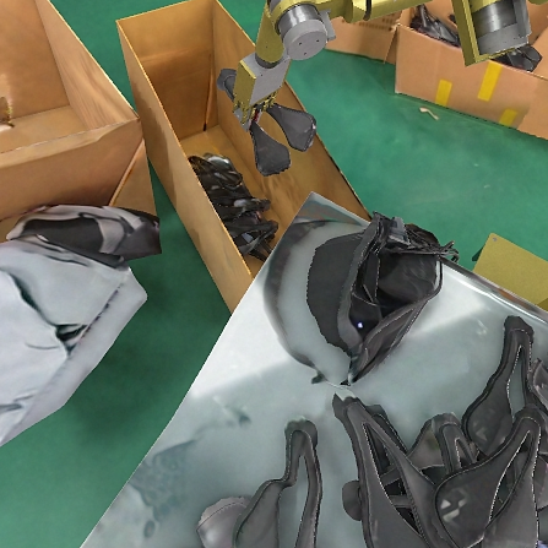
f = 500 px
From this vantage point, how far off is the black bag at (364, 283)? Round it.
Answer: 0.76 m
Camera distance of the saddle at (493, 407)? Round it.
Answer: 0.77 m
Where along the depth axis is pixel (303, 49), counting from the camera? Round it.
Answer: 0.72 m
Camera-to-pixel (233, 33) range? Round it.
Answer: 1.44 m
Using depth, how far is pixel (114, 477) from the saddle at (493, 407)? Round it.
Answer: 1.08 m
